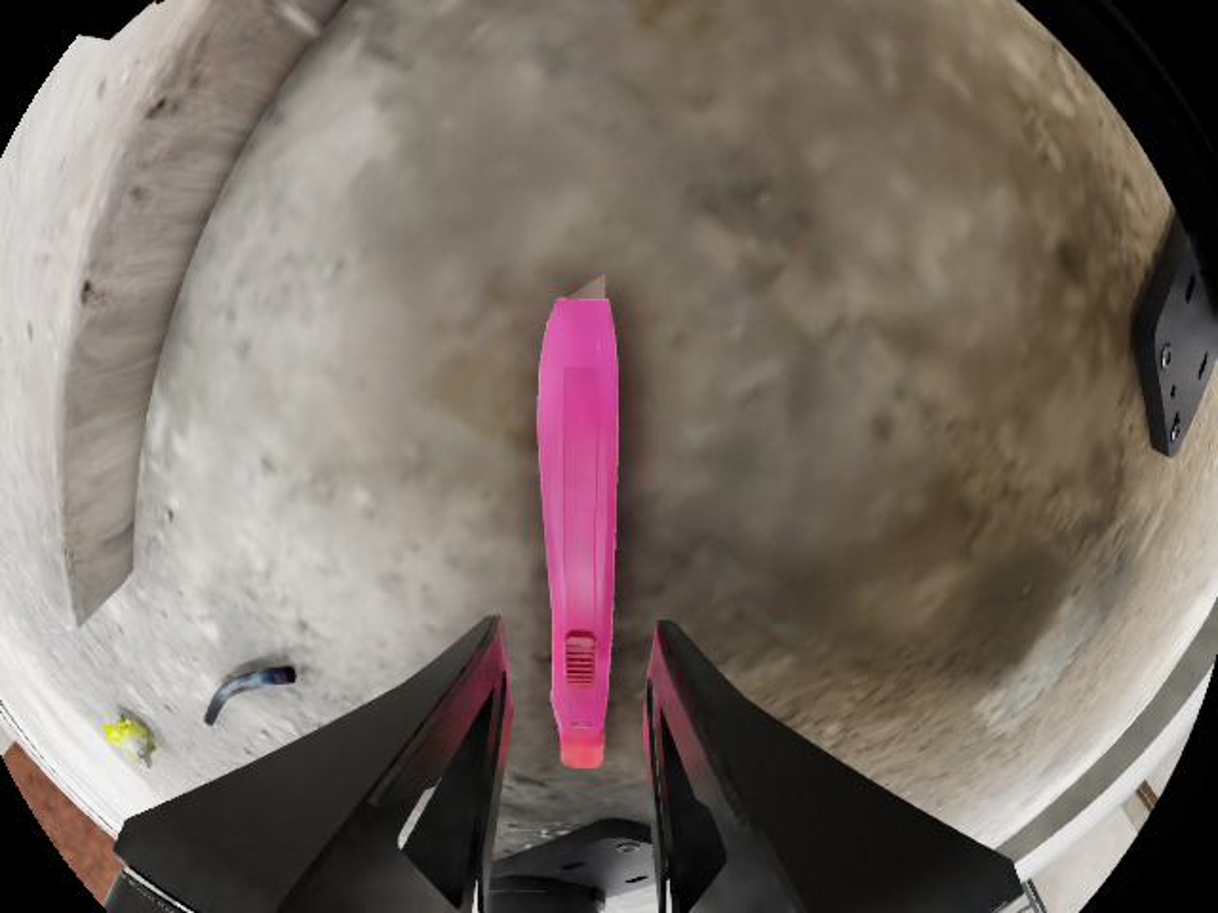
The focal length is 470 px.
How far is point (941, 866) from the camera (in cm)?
2.1
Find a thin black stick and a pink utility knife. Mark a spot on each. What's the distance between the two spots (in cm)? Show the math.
Thin black stick: pixel (217, 702), depth: about 12.7 cm
Pink utility knife: pixel (579, 577), depth: about 9.9 cm
Offset in the image plane: about 17.4 cm
Depth offset = 12.7 - 9.9 = 2.8 cm
Total distance = sqrt(offset in the image plane^2 + depth offset^2) = sqrt(17.4^2 + 2.8^2) = 17.6 cm
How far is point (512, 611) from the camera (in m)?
0.11
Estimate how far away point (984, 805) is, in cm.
20.0
